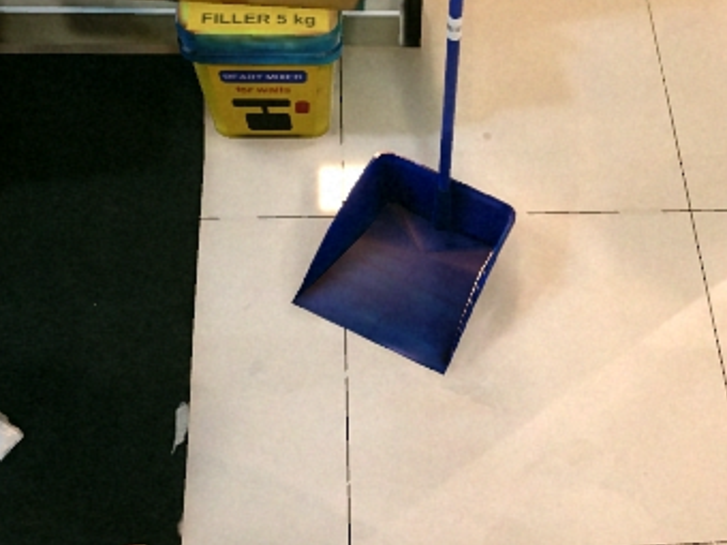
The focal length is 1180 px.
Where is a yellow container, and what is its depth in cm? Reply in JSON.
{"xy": [227, 52], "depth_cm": 183.0}
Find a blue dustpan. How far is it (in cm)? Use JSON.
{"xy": [403, 272], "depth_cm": 192.6}
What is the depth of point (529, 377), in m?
1.856
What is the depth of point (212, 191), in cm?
197.1
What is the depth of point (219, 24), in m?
1.805
